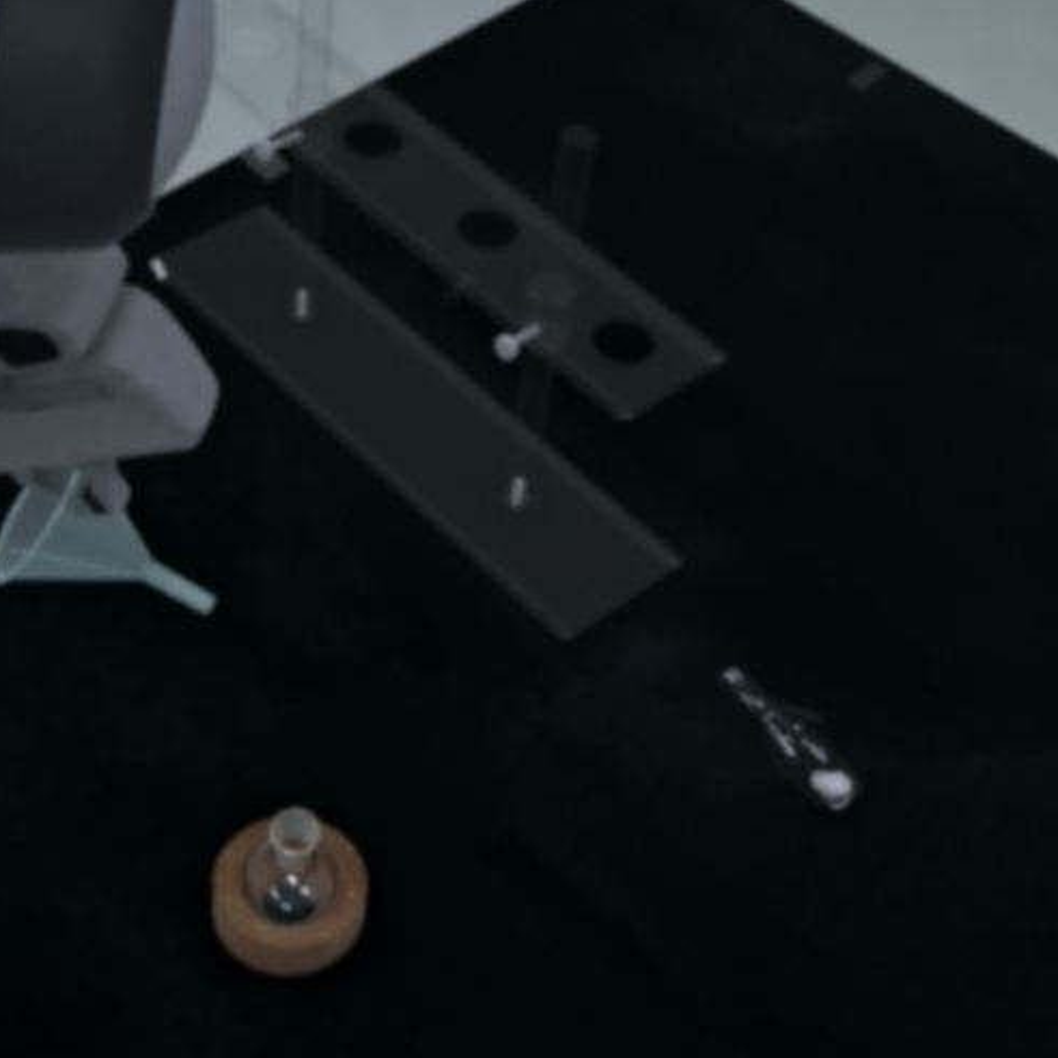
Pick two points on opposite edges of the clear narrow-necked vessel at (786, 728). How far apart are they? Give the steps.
Real span ≈ 10.1 cm
Endpoints: (728, 670), (855, 797)
Span in pixels = √((855 − 728)² + (797 − 670)²) = 180 px
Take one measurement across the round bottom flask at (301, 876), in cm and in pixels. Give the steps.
Real span ≈ 4.8 cm
Endpoints: (256, 846), (334, 898)
Span in pixels = √((334 − 256)² + (898 − 846)²) = 94 px
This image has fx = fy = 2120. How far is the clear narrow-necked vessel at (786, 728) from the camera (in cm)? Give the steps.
Distance = focal length × real span / span in pixels = 2120 × 10.1 / 180 = 119.0 cm
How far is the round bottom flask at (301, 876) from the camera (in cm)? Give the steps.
Distance = focal length × real span / span in pixels = 2120 × 4.8 / 94 = 108.3 cm
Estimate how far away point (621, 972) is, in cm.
111.3
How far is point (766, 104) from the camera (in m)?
1.590
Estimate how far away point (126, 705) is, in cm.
118.9
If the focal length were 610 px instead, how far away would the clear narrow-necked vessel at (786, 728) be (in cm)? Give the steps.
Distance = focal length × real span / span in pixels = 610 × 10.1 / 180 = 34.2 cm
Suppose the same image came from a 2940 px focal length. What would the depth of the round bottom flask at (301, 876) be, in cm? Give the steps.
Distance = focal length × real span / span in pixels = 2940 × 4.8 / 94 = 150.1 cm
